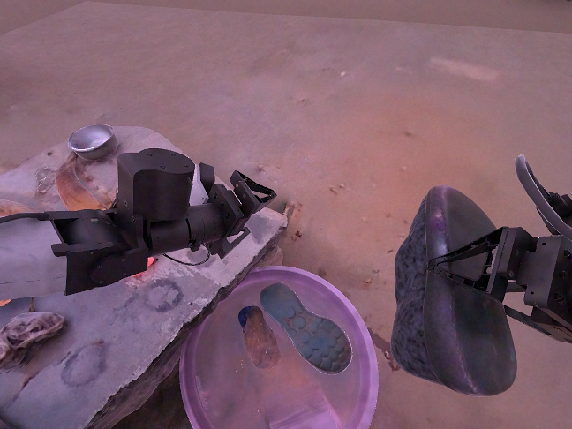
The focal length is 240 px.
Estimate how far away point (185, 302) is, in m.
0.50
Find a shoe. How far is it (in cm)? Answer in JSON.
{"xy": [319, 342], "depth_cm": 59.2}
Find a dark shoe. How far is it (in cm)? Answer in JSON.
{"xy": [447, 344], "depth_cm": 23.4}
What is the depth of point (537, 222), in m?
0.93
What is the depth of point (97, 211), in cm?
26.2
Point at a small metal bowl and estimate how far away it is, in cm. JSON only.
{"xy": [87, 143], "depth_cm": 81.4}
